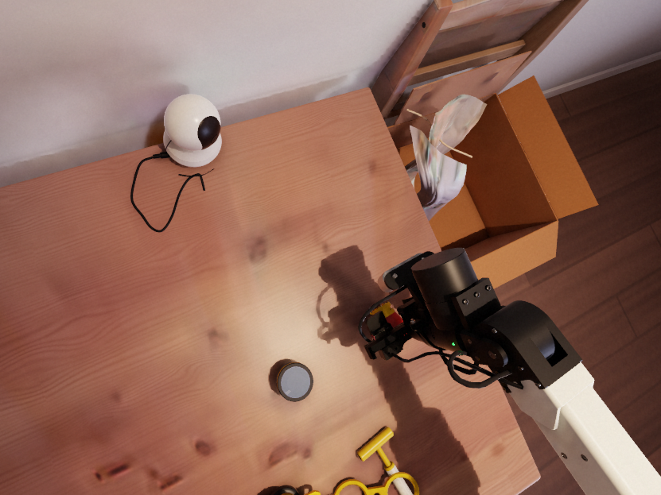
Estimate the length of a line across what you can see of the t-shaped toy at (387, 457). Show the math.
Actual span ~ 6.2 cm
Edges: (371, 439), (399, 471)
Apparent span = sqrt((399 - 371)**2 + (471 - 439)**2) = 43 px
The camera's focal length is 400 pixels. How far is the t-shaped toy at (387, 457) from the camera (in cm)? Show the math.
Distance = focal length * actual span / apparent span = 400 * 6.2 / 43 = 57.7 cm
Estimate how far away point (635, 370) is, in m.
1.656
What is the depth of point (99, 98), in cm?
51.5
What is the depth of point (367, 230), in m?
0.682
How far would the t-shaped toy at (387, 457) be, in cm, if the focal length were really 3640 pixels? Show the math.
Distance = focal length * actual span / apparent span = 3640 * 6.2 / 43 = 524.8 cm
